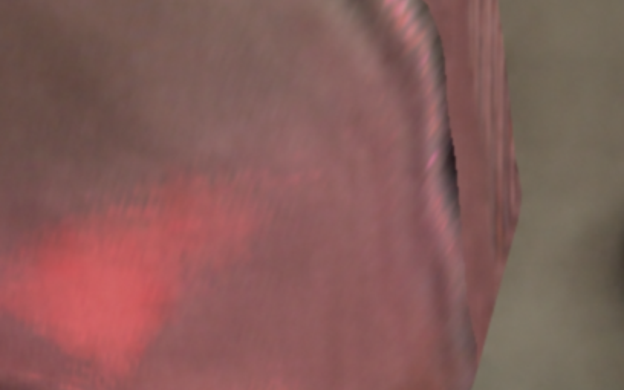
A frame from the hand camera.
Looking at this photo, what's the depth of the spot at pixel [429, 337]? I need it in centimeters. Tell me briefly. 14.2 centimeters from the camera.
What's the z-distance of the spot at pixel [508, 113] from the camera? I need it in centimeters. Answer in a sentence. The depth is 15.2 centimeters.
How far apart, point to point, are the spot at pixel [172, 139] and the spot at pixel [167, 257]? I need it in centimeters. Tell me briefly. Approximately 1.2 centimeters.
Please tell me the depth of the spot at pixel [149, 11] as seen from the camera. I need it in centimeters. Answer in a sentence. It's 14.1 centimeters away.
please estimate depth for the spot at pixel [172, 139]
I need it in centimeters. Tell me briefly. About 14.0 centimeters.
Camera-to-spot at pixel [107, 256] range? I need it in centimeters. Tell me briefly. Roughly 14.0 centimeters.
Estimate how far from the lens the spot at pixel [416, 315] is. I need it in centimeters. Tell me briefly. Somewhere near 14.1 centimeters.
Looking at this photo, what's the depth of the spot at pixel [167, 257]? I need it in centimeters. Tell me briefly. Depth: 13.9 centimeters.
